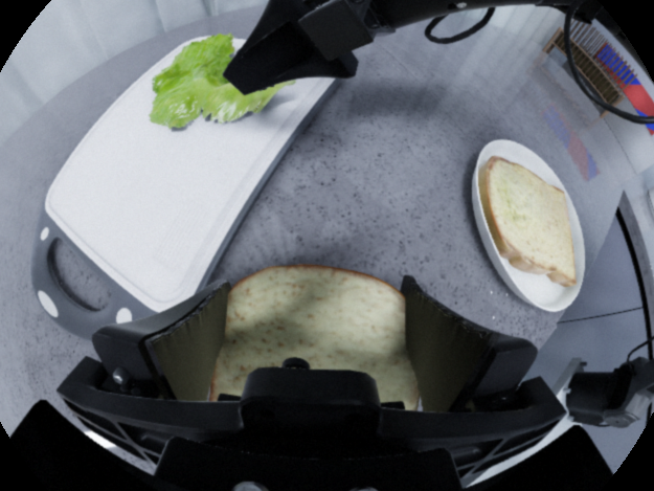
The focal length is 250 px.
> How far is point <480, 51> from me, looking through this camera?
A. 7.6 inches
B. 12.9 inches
B. 12.9 inches
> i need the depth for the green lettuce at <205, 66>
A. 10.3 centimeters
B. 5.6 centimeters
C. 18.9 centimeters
C. 18.9 centimeters
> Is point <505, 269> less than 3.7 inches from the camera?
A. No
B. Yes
A. No
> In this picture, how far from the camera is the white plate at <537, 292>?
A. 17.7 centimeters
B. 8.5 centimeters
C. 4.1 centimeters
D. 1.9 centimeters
A. 17.7 centimeters
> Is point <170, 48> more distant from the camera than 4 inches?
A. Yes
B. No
A. Yes
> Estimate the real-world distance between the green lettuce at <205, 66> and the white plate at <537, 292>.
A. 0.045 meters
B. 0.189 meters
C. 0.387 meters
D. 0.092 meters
C. 0.387 meters
